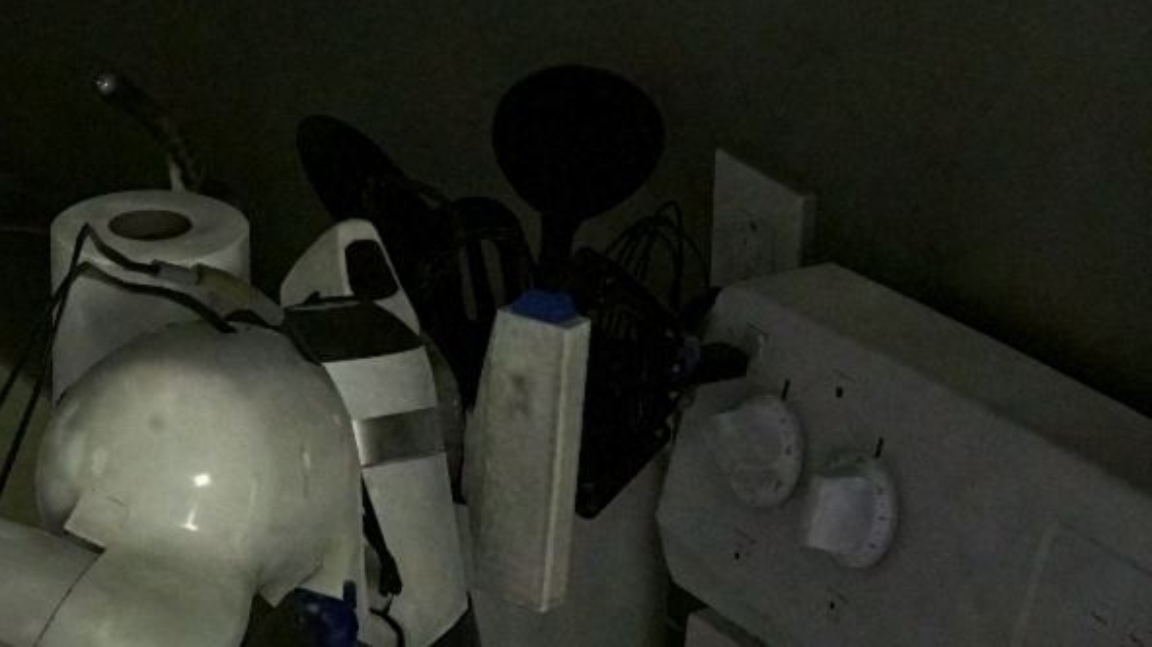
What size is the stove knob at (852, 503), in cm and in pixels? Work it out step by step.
Real span ≈ 5.2 cm
Edges: (837, 561), (866, 452)
Apparent span = sqrt((866 - 837)^2 + (561 - 452)^2) = 113 px
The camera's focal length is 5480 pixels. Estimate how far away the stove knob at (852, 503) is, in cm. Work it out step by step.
Distance = focal length * real span / apparent span = 5480 * 5.2 / 113 = 252.2 cm
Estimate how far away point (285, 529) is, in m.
1.995
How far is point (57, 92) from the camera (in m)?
3.315
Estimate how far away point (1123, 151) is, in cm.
244.7
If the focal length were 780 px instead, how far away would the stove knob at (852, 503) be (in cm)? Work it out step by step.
Distance = focal length * real span / apparent span = 780 * 5.2 / 113 = 35.9 cm
